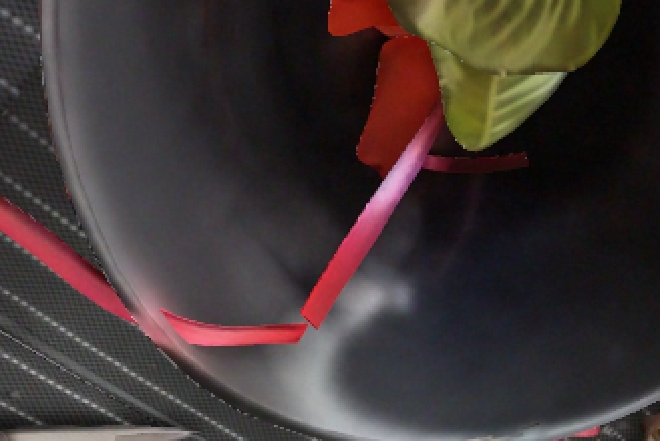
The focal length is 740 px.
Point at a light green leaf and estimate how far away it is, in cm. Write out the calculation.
Position in the image: (471, 99)
Endpoints: (476, 150), (493, 74)
Size in pixels = sqrt((493 - 476)**2 + (150 - 74)**2) = 78 px
True size ~ 2.5 cm
Depth = focal length * true size / size in pixels = 740 * 2.5 / 78 = 23.7 cm
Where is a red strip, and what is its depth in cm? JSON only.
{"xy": [393, 109], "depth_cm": 24.2}
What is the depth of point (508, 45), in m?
0.231
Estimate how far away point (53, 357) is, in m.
0.298
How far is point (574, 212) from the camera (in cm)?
26.4
